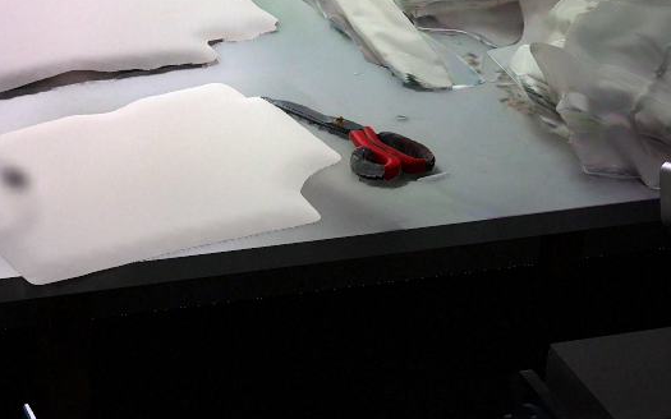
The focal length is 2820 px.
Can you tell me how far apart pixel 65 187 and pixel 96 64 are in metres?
0.35

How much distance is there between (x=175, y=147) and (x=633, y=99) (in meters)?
0.59

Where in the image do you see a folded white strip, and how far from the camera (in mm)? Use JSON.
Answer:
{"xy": [382, 45], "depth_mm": 3901}

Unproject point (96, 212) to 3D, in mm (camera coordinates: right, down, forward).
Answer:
(-290, 4, 3426)

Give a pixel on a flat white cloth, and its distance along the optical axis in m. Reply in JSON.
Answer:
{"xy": [122, 184], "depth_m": 3.497}

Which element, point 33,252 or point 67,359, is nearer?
point 33,252

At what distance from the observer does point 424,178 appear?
3.59 meters

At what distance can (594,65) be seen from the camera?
3.71 metres

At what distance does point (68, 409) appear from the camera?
3.77 metres

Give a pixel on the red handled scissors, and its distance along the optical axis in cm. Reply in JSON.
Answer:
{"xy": [384, 156], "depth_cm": 359.4}

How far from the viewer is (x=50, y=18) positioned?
3884 millimetres

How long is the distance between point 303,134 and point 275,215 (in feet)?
0.78

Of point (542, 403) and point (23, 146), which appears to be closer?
point (542, 403)

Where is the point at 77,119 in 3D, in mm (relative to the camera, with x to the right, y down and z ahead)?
(-335, -117, 3655)

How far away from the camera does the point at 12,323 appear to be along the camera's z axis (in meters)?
4.81

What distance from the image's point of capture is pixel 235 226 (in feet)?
11.24

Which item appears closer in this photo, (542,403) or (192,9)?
(542,403)

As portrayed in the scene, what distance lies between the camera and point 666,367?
287.4 centimetres

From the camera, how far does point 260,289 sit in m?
4.96
